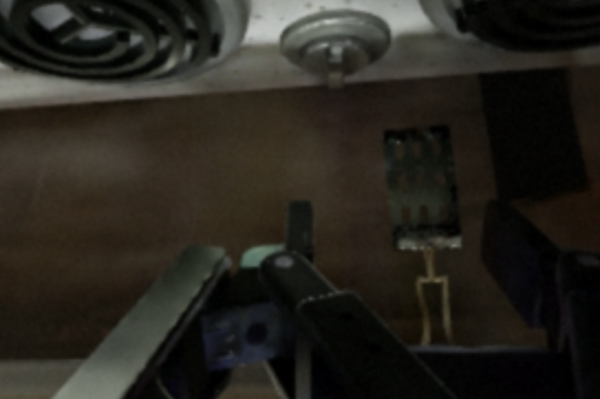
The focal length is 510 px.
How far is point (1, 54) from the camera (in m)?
0.225
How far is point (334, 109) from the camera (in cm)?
29.4
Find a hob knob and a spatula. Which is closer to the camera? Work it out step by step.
Hob knob: pixel (347, 49), depth ~ 23.7 cm
Spatula: pixel (411, 164), depth ~ 21.3 cm
Comparison: 21.3 < 23.7
Closer to the camera: spatula
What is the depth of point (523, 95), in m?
0.281
